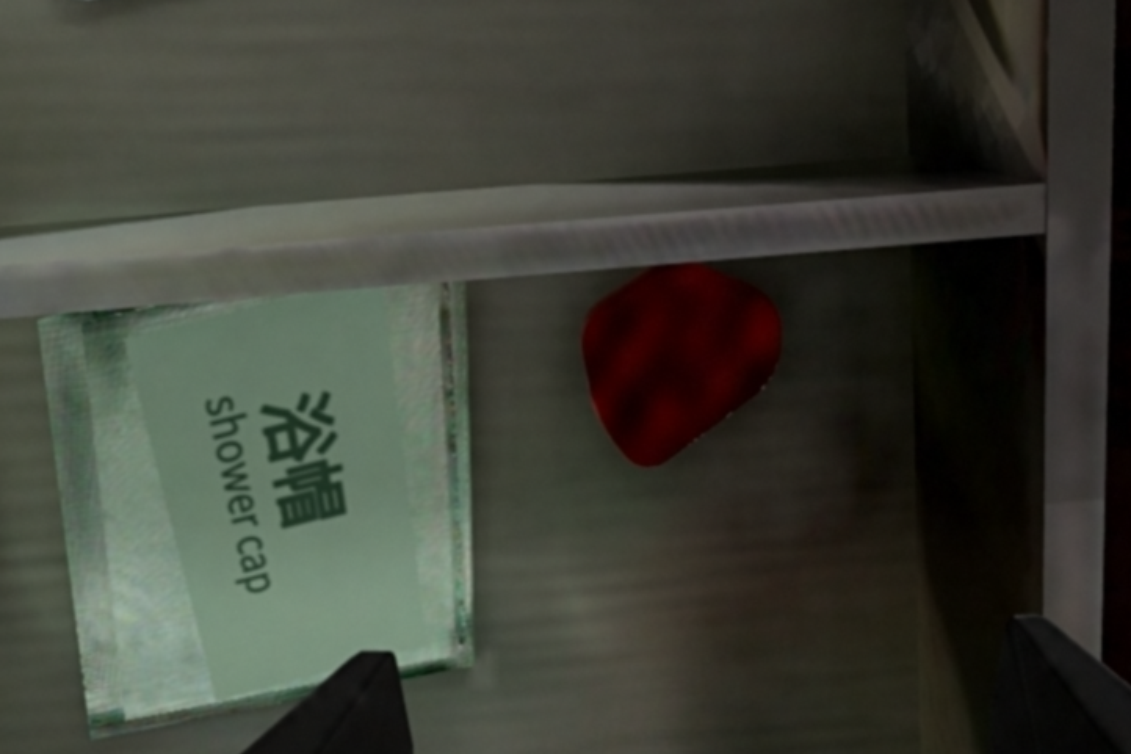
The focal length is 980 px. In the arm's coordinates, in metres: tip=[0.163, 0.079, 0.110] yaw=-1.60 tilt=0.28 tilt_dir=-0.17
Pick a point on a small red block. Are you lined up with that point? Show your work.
Small red block: at (644, 366)
Spot straight below the gripper: (681, 356)
Gap right in the picture: about -0.007 m
Gap up in the picture: about -0.002 m
Picture right, in the arm's axes = (cos(yaw), sin(yaw)) = (cos(-1.60), sin(-1.60)) = (-0.029, -1.000)
Picture up, in the arm's axes = (-sin(yaw), cos(yaw)) = (1.000, -0.029)
Move = gap right * picture right + gap up * picture up = -0.007 * (-0.029, -1.000) + (-0.002) * (1.000, -0.029) = (-0.002, 0.007) m
New position = tip + move = (0.163, 0.079) + (-0.002, 0.007) = (0.161, 0.086) m
Length of the move = sqrt((-0.002)^2 + 0.007^2) = 0.007 m
Lined up (within 0.02 m)? 0.007 < 0.02, so yes
